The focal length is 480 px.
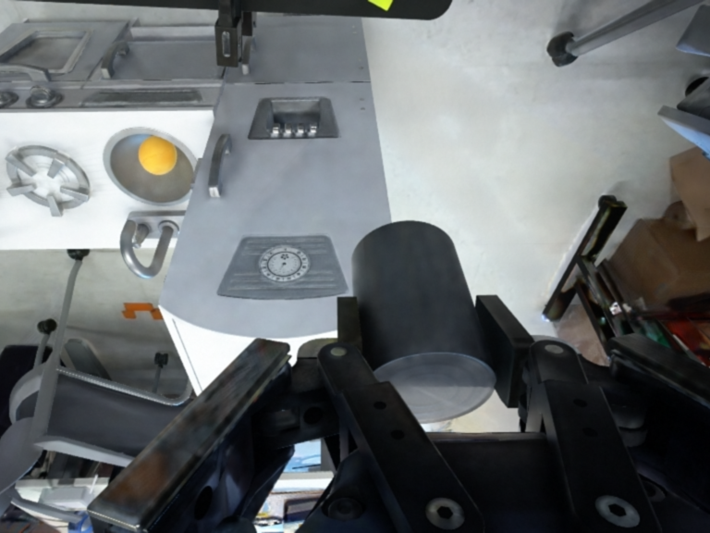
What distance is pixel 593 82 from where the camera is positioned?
4.021ft

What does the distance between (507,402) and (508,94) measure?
4.069 ft

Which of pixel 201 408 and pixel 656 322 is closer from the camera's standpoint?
pixel 201 408

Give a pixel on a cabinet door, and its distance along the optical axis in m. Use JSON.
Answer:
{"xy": [152, 58], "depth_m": 0.871}

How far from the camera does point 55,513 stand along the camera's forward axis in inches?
58.48

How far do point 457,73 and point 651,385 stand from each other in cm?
119.3

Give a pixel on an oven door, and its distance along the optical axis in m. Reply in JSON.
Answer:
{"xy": [45, 49], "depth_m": 0.906}

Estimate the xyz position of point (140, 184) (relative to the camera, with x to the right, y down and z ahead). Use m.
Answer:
(-0.398, -0.151, 0.855)

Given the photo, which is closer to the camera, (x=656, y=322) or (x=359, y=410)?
(x=359, y=410)

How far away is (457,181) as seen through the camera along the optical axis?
1426 millimetres

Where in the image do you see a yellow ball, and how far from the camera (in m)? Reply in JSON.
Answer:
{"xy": [158, 151], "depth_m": 0.800}

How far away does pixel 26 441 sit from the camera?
116.4 centimetres

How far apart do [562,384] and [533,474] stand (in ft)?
0.076

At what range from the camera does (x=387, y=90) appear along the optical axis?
3.947 feet

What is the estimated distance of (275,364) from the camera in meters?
0.115

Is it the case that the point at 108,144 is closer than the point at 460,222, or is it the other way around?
the point at 108,144

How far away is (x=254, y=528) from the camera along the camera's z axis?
0.084 meters

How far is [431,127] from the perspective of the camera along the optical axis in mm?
1288

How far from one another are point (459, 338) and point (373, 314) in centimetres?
2.9

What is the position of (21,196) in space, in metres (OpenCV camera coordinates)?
(-0.610, -0.128, 0.833)
